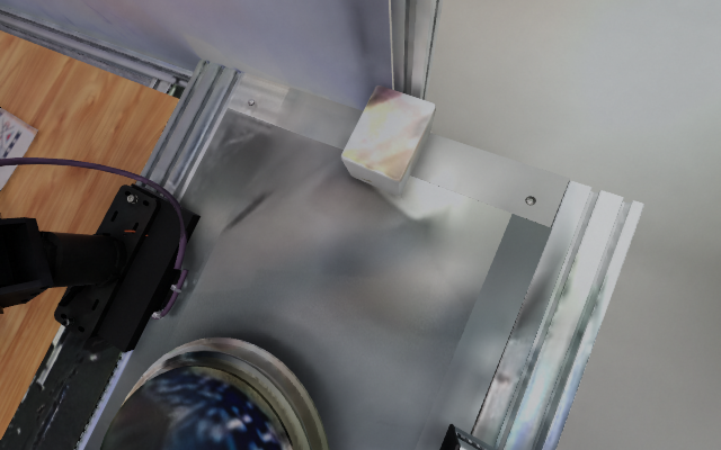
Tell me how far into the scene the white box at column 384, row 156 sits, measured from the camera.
About 23.0 centimetres.
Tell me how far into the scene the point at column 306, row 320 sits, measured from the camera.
About 27.8 centimetres.
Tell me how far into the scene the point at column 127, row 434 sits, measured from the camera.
About 23.2 centimetres.
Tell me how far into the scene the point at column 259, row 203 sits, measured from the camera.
About 30.9 centimetres.
